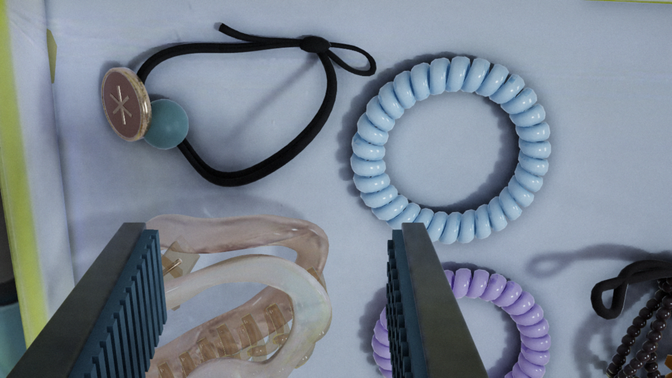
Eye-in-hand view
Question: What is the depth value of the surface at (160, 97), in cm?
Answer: Close to 22.5 cm.

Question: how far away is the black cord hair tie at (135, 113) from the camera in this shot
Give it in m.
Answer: Around 0.213 m.

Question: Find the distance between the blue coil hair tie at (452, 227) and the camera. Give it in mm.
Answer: 227 mm or so.

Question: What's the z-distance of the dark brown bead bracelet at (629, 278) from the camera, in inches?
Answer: Approximately 8.8 in.

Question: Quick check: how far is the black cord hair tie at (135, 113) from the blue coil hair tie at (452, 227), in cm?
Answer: About 9.5 cm apart.

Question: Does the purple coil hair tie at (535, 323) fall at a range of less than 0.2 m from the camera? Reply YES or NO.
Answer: NO

